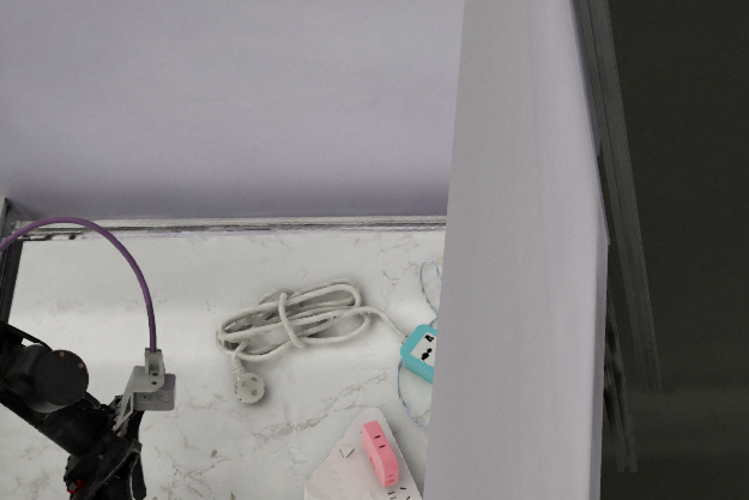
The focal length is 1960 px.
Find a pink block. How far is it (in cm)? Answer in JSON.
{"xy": [387, 476], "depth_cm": 213.6}
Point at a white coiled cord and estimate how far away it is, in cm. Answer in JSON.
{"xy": [248, 383], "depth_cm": 227.6}
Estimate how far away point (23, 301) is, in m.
2.40
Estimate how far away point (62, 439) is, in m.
2.05
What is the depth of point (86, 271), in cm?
241.1
